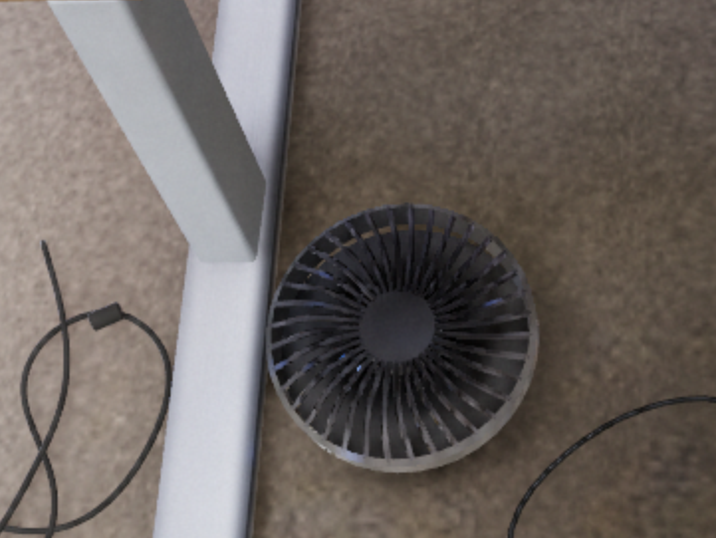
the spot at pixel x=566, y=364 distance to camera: 1.16 m
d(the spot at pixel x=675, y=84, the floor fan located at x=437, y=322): 0.33 m
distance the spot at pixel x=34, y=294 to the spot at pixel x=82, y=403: 0.12 m
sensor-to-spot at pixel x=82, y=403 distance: 1.22 m
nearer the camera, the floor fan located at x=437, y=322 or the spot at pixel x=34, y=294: the floor fan located at x=437, y=322
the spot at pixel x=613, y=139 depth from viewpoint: 1.25 m
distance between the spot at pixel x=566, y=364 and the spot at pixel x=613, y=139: 0.21 m
